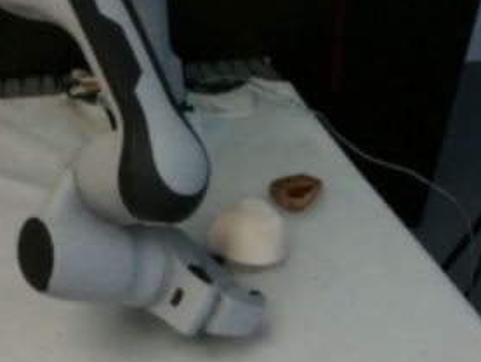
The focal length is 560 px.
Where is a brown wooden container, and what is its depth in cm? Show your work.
Position in the image: (296, 206)
Edges: (269, 193), (319, 193)
Span in the image = 319 - 269 = 50 px
Physical span ~ 8.2 cm
Depth = focal length * physical span / span in the image = 560 * 8.2 / 50 = 91.8 cm
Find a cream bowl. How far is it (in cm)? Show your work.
Position in the image: (249, 237)
Edges: (208, 231), (286, 231)
Span in the image = 286 - 208 = 78 px
Physical span ~ 11.0 cm
Depth = focal length * physical span / span in the image = 560 * 11.0 / 78 = 79.0 cm
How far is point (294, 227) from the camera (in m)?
0.882
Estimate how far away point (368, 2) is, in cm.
143.1
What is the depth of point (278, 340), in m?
0.704
